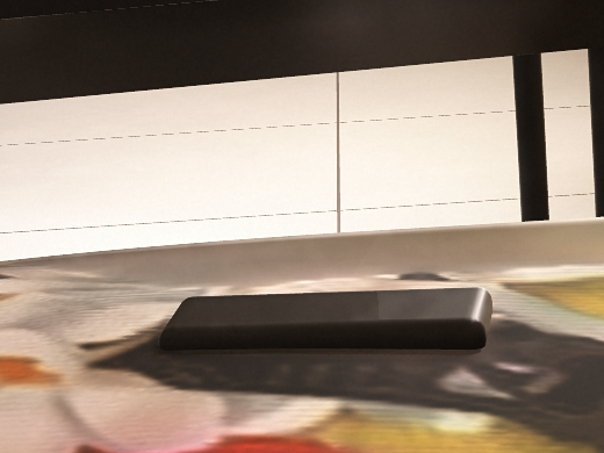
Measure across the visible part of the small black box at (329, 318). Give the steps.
True size ≈ 10.9 cm
Edge pixels: (169, 319), (491, 318)
Apparent size = √((491 − 169)² + (319 − 318)²) = 322 px
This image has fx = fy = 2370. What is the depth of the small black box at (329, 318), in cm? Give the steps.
Depth = focal length × true size / apparent size = 2370 × 10.9 / 322 = 80.2 cm
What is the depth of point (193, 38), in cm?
101.4
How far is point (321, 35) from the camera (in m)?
1.020
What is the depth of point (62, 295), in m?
0.870
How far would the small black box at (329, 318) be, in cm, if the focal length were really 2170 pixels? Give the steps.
Depth = focal length × true size / apparent size = 2170 × 10.9 / 322 = 73.5 cm
